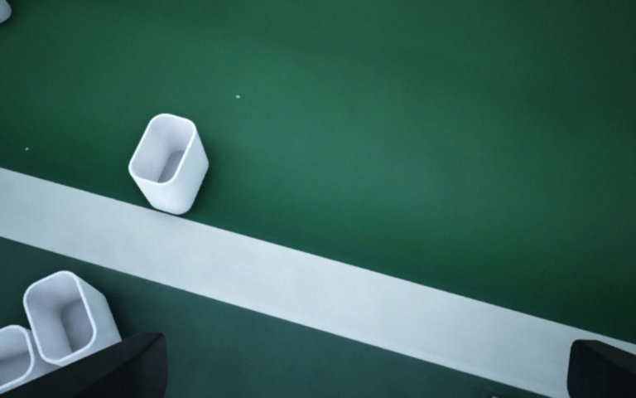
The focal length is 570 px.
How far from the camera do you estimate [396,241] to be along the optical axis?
0.333m

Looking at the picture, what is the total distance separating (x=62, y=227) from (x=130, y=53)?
128 mm

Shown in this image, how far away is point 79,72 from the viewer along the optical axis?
1.240ft

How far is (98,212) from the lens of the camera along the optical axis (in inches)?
13.25

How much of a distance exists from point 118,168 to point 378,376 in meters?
0.198

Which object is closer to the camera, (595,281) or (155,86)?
(595,281)

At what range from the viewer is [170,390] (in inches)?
11.74

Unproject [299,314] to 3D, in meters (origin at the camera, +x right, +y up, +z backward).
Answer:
(-0.010, -0.064, -0.314)

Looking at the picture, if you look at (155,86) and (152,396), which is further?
(155,86)

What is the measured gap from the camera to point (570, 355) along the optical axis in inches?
4.06

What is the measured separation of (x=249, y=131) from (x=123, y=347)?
0.277 metres

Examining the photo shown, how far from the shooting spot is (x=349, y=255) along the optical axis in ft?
1.081

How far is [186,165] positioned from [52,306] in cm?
10.2

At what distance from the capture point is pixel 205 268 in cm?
32.4

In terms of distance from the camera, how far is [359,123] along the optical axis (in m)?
0.365

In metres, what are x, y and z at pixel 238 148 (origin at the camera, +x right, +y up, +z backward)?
(-0.050, 0.031, -0.356)

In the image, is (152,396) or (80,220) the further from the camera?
(80,220)
